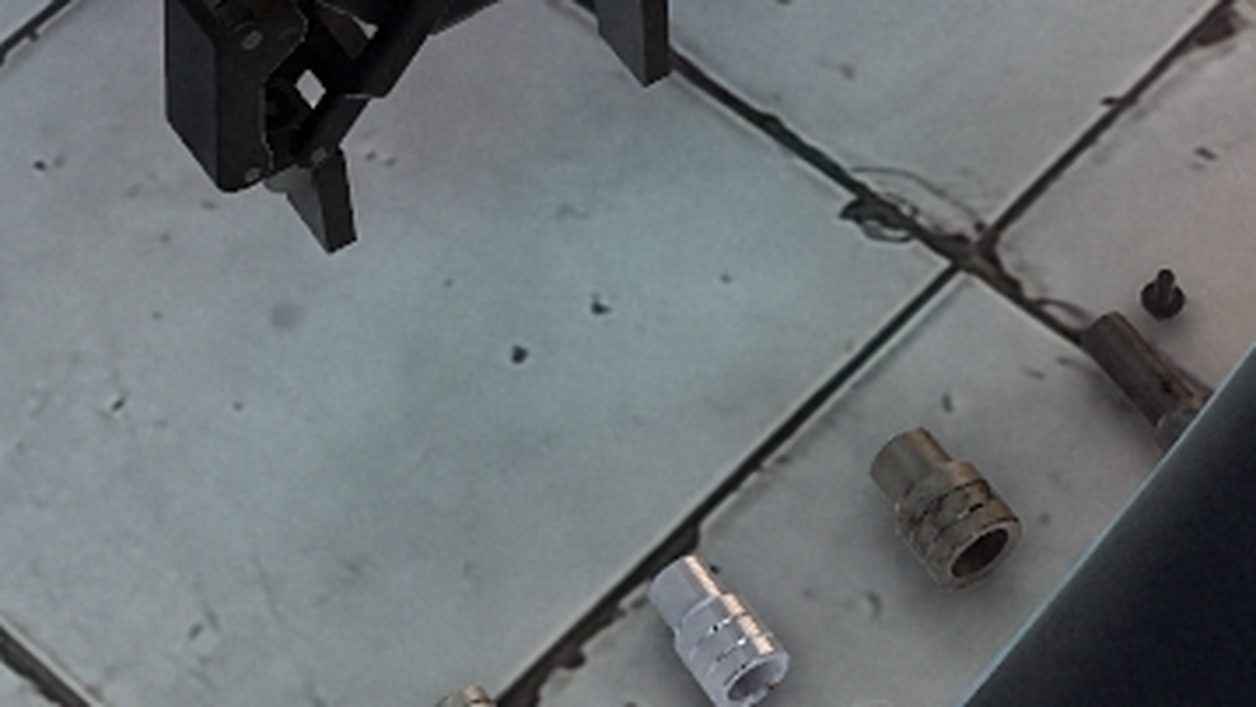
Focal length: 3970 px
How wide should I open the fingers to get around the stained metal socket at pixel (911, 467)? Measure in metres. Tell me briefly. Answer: Maybe 0.031 meters.
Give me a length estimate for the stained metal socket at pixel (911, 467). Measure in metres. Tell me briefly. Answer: Looks like 0.049 meters.
